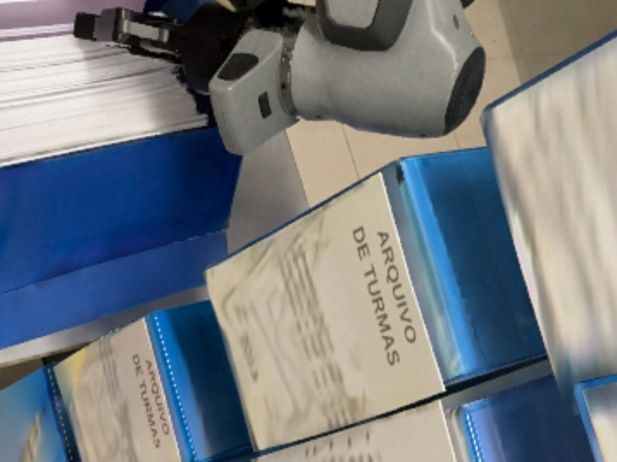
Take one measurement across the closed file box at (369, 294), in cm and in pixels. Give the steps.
Physical size ~ 12.9 cm
Edge pixels: (339, 191), (402, 406)
Apparent size = sqrt((402 - 339)**2 + (406 - 191)**2) = 224 px
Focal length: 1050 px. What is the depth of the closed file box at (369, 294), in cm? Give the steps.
Depth = focal length * physical size / apparent size = 1050 * 12.9 / 224 = 60.5 cm
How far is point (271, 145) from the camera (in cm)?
125.3
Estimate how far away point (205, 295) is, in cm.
115.7
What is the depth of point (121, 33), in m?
0.808
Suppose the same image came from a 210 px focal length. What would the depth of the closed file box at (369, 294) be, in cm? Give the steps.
Depth = focal length * physical size / apparent size = 210 * 12.9 / 224 = 12.1 cm
